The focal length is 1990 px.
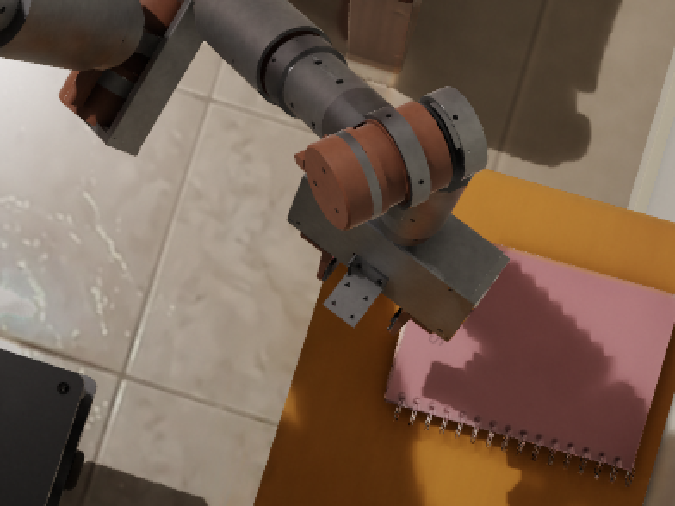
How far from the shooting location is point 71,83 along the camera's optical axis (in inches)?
56.13

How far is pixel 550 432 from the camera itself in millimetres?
1600

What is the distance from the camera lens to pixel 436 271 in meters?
1.329

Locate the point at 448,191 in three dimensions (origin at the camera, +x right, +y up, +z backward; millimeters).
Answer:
(68, 38, -1236)

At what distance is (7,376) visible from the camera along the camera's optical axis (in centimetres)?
201.4

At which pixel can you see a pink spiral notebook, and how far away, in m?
(575, 379), 1.604 m

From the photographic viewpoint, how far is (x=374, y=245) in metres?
1.351

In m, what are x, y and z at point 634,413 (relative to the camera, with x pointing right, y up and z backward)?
(0.236, -0.128, -1.600)

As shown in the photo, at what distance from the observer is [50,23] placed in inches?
49.35

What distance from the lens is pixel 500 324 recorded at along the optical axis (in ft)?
5.284

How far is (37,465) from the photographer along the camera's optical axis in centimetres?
200.4
